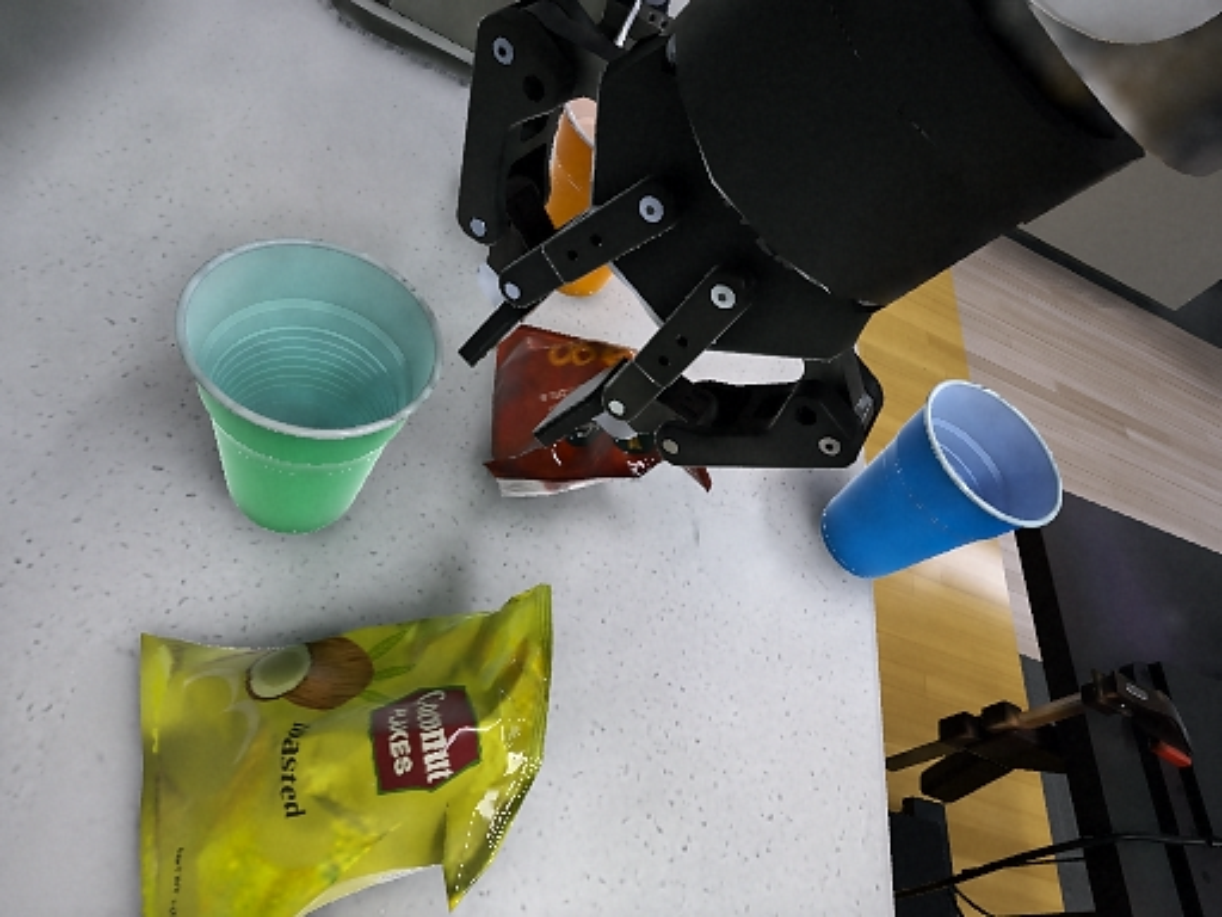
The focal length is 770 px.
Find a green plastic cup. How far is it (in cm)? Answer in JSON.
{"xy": [285, 385], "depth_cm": 36.1}
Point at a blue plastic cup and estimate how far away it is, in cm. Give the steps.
Position in the image: (960, 454)
Edges: (911, 415), (954, 548)
Size in pixels = √((954 - 911)² + (548 - 415)²) = 140 px
Real size ≈ 7.8 cm
Depth = focal length · real size / size in pixels = 770 · 7.8 / 140 = 42.9 cm
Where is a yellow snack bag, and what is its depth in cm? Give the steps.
Position in the image: (402, 760)
Edges: (143, 758), (543, 745)
Size in pixels = √((543 - 143)² + (758 - 745)²) = 400 px
Real size ≈ 15.1 cm
Depth = focal length · real size / size in pixels = 770 · 15.1 / 400 = 29.1 cm
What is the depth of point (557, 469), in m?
0.38
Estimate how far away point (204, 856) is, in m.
0.27
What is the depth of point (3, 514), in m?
0.32
